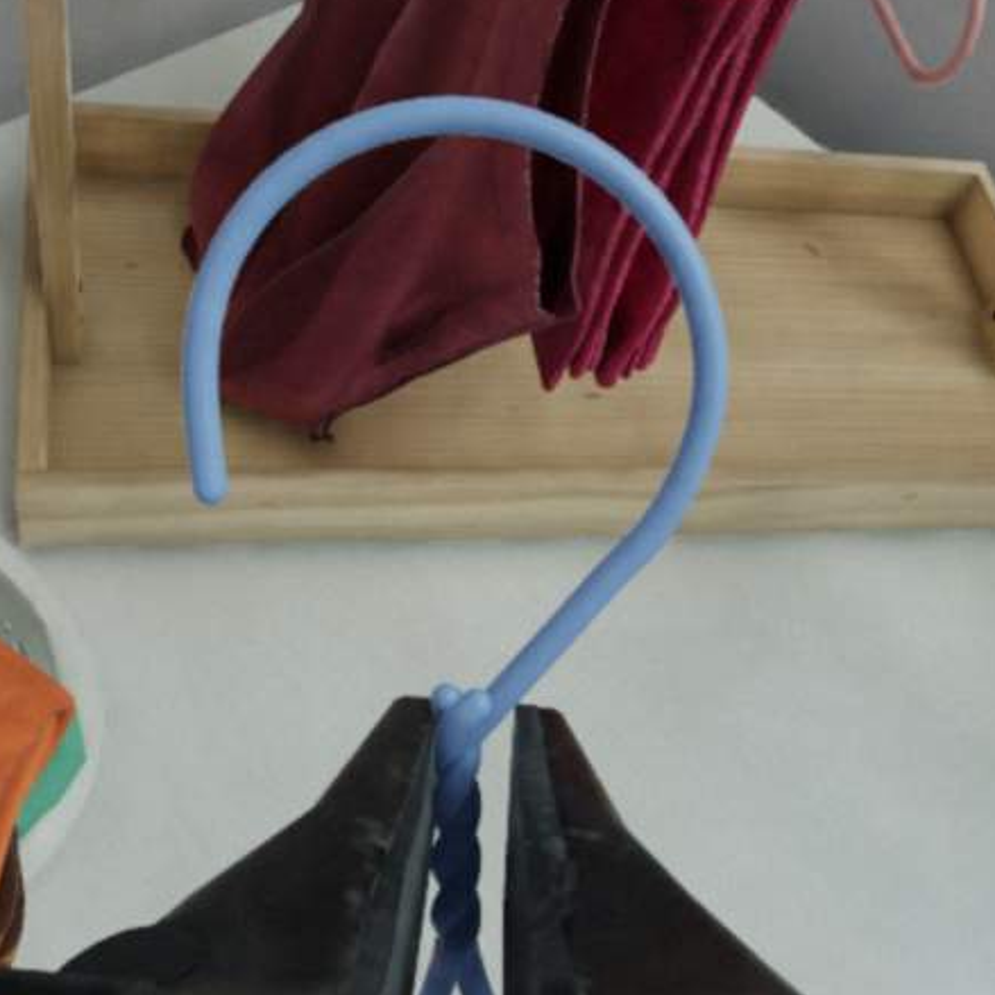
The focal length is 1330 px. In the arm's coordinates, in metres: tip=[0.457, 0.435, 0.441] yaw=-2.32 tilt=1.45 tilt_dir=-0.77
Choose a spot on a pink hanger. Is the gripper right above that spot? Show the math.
Pink hanger: pixel (882, 7)
Spot straight below the gripper: below the picture
Gap right in the picture ≈ 0.102 m
Gap up in the picture ≈ 0.233 m
Picture right, in the arm's axes = (cos(yaw), sin(yaw)) = (cos(-2.32), sin(-2.32)) = (-0.681, -0.732)
Picture up, in the arm's axes = (-sin(yaw), cos(yaw)) = (0.732, -0.681)
Move = gap right · picture right + gap up · picture up = 0.102 · (-0.681, -0.732) + 0.233 · (0.732, -0.681) = (0.101, -0.233) m
Target = tip + move = (0.457, 0.435) + (0.101, -0.233) = (0.558, 0.202) m
Length of the move = √(0.101² + (-0.233)²) = 0.254 m
Lined up (within 0.02 m)? 0.254 ≥ 0.02, so no
